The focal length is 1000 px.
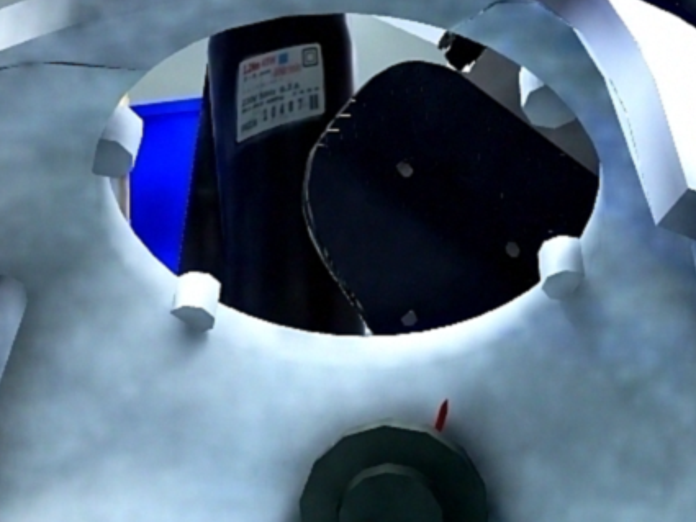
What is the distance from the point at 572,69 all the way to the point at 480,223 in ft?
0.236

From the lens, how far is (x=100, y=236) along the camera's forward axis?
0.268ft

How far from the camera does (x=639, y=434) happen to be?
0.084 metres

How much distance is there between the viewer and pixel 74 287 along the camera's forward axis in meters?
0.083

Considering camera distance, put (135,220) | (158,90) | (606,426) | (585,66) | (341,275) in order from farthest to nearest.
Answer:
(158,90), (135,220), (341,275), (606,426), (585,66)

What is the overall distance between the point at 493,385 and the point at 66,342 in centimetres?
3.8

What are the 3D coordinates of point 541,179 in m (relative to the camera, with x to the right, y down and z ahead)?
(0.027, -0.011, 0.139)

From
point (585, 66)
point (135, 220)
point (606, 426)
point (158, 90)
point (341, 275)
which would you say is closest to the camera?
point (585, 66)

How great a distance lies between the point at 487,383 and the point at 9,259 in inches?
1.68

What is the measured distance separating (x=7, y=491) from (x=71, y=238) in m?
0.022

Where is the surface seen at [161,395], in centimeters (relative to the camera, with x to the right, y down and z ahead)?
(-1.7, 1.2, 9.1)

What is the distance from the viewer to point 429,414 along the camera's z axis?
9.4 centimetres

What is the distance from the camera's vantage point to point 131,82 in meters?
0.069

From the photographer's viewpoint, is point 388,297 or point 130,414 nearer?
point 130,414

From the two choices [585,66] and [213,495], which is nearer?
[585,66]

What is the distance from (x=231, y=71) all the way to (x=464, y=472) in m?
0.186

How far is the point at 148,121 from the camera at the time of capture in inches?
43.05

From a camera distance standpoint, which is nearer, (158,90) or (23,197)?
(23,197)

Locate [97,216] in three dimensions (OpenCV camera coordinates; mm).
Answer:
(-20, -4, 80)

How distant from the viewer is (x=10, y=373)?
0.271ft

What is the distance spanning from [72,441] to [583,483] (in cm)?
4.5

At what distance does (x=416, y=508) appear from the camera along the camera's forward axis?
0.090 meters

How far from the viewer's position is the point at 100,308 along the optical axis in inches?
3.36
